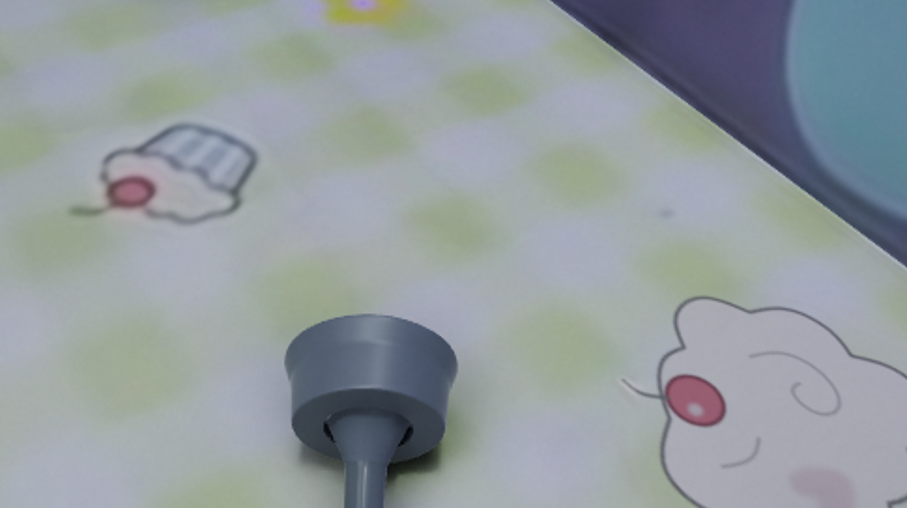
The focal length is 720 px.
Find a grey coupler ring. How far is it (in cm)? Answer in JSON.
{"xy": [369, 370], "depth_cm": 13.1}
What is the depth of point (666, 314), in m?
0.185
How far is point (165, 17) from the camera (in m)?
0.250
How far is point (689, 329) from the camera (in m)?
0.182
